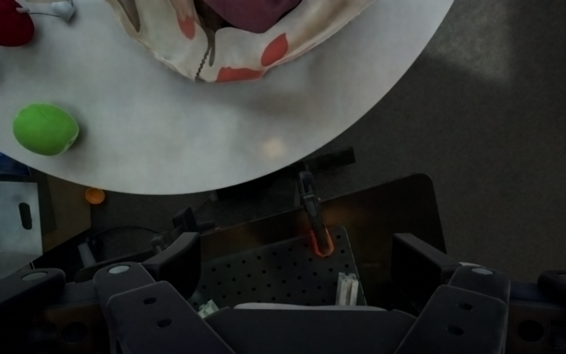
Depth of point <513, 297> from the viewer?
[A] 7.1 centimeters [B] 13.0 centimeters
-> [A] 7.1 centimeters
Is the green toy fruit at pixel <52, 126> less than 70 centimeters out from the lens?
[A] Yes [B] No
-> [A] Yes
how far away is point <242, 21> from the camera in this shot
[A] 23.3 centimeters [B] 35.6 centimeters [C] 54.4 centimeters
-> [B] 35.6 centimeters
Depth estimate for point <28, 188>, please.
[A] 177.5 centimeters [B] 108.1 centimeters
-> [B] 108.1 centimeters
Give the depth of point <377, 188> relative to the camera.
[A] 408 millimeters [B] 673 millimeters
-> [A] 408 millimeters
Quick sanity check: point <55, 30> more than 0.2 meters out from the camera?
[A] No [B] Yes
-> [B] Yes
